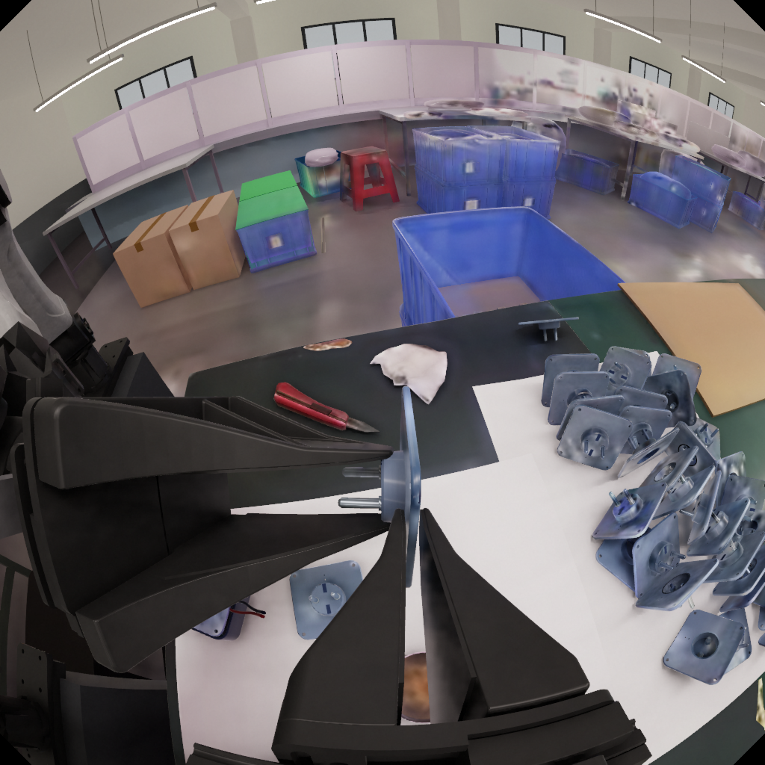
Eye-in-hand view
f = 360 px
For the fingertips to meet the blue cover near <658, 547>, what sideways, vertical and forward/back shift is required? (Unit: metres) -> right 0.230 m, down 0.111 m and forward 0.088 m
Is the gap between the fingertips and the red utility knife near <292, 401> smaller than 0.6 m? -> yes
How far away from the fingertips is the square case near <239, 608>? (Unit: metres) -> 0.230 m
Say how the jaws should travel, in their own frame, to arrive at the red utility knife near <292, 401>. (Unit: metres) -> left 0.114 m, down 0.019 m and forward 0.287 m
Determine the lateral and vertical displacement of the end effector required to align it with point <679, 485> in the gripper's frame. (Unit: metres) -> right 0.276 m and down 0.071 m
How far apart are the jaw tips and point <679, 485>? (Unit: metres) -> 0.310 m
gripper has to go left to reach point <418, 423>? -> no
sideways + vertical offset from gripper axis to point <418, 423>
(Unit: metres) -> right 0.029 m and down 0.038 m
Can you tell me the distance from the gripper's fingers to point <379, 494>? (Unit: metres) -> 0.220 m
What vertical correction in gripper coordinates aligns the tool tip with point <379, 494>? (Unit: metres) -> down 0.091 m
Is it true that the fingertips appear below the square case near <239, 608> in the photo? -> no
